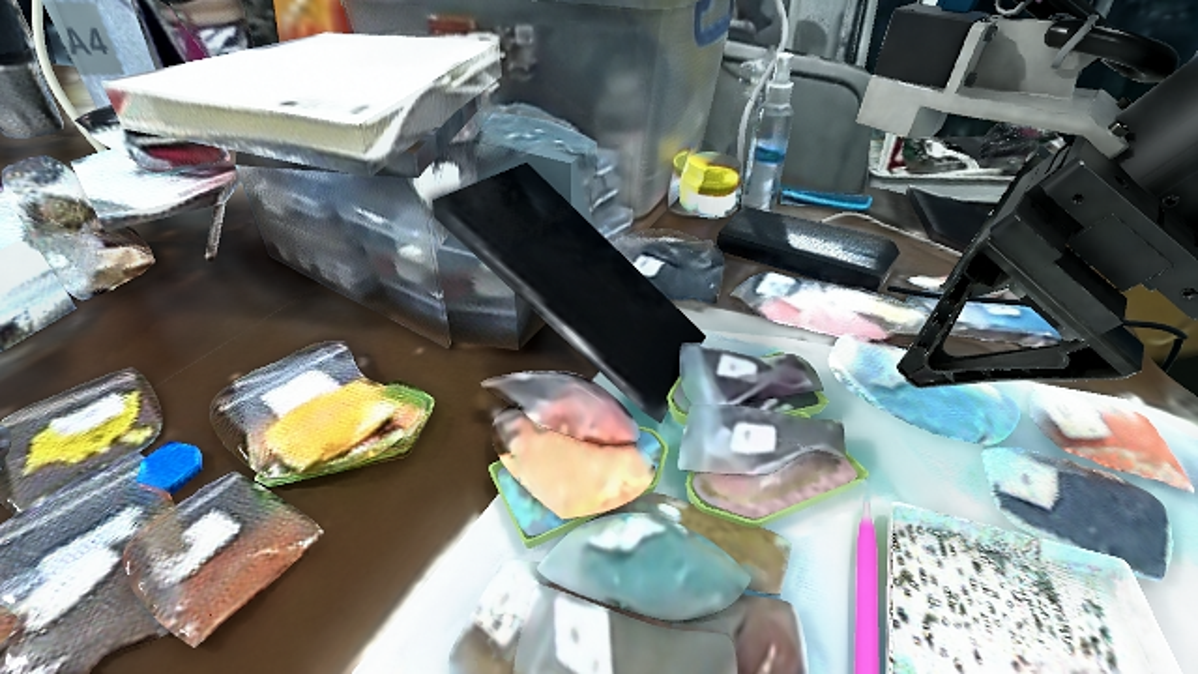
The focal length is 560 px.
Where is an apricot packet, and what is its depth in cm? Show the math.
Pixel: (538, 465)
Endpoints: (496, 450), (641, 492)
Size in pixels = sqrt((641 - 496)**2 + (492 - 450)**2) = 151 px
Real size ~ 6.8 cm
Depth = focal length * real size / size in pixels = 560 * 6.8 / 151 = 25.2 cm
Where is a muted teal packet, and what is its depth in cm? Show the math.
Pixel: (635, 571)
Endpoints: (564, 537), (739, 595)
Size in pixels = sqrt((739 - 564)**2 + (595 - 537)**2) = 184 px
Real size ~ 6.8 cm
Depth = focal length * real size / size in pixels = 560 * 6.8 / 184 = 20.7 cm
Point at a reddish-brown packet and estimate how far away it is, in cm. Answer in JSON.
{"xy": [253, 528], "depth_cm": 22.6}
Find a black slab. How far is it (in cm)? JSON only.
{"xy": [528, 240], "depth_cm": 30.3}
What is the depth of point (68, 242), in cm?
37.3
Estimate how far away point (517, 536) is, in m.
0.230
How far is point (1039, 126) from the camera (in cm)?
19.9
